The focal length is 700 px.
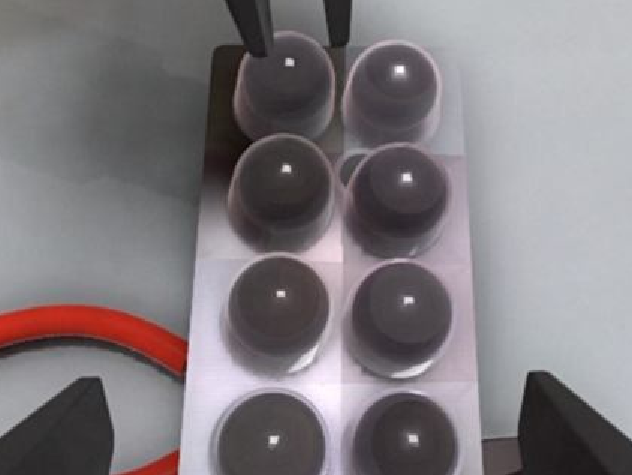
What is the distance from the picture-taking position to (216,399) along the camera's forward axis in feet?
0.52

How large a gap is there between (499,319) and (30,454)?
5.02 inches

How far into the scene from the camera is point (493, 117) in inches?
8.38

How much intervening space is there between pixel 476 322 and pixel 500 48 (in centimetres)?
9.7

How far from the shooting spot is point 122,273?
192 mm

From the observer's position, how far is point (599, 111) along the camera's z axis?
213 millimetres

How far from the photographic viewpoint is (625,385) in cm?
17.2

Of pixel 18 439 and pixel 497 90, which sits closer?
pixel 18 439

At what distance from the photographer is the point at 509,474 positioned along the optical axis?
0.16 metres

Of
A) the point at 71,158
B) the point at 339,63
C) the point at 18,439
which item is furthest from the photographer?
the point at 71,158

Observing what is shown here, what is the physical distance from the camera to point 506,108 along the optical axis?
0.21m

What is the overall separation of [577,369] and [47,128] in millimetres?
167

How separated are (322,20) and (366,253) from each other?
10.0cm

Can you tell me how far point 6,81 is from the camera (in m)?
0.23

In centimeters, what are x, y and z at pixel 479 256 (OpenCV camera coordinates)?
(4.5, 0.5, 19.1)

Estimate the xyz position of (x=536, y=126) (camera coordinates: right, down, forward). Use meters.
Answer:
(0.068, -0.034, 0.211)

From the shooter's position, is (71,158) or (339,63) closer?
(339,63)
